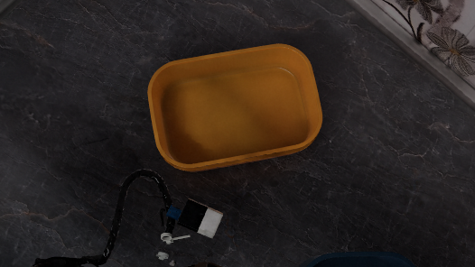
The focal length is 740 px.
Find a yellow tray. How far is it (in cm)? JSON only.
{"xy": [217, 101], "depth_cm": 114.5}
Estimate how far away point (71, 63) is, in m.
1.168
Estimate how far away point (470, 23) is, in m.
1.130
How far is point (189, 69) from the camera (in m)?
1.113
